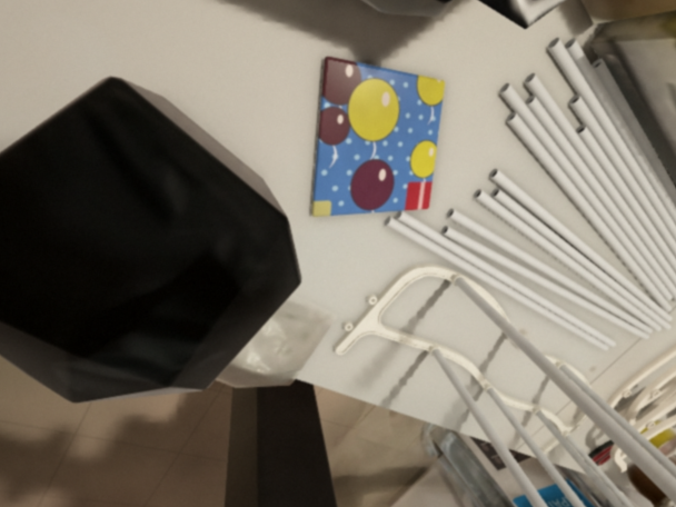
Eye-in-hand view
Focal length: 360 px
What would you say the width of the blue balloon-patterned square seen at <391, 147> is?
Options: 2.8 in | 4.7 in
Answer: 4.7 in
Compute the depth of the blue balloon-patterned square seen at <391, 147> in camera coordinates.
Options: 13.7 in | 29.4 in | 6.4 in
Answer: 13.7 in
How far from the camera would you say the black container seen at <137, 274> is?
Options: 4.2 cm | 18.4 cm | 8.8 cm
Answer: 18.4 cm
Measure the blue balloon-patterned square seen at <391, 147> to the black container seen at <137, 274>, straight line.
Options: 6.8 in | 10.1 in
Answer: 10.1 in
